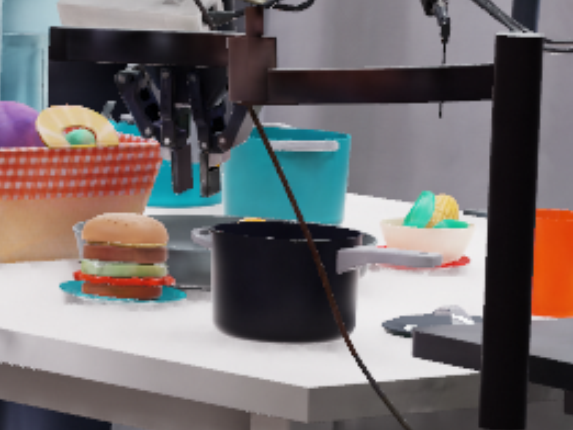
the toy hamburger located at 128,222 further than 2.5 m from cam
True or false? True
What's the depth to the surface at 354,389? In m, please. About 4.06 m
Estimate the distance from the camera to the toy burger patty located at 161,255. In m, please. About 4.45 m
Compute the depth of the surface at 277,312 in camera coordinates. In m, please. About 4.24 m
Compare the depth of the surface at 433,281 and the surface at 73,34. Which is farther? The surface at 433,281
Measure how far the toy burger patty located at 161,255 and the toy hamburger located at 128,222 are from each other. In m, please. About 0.04 m
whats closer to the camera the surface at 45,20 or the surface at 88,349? The surface at 88,349
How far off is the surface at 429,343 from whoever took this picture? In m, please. About 4.04 m
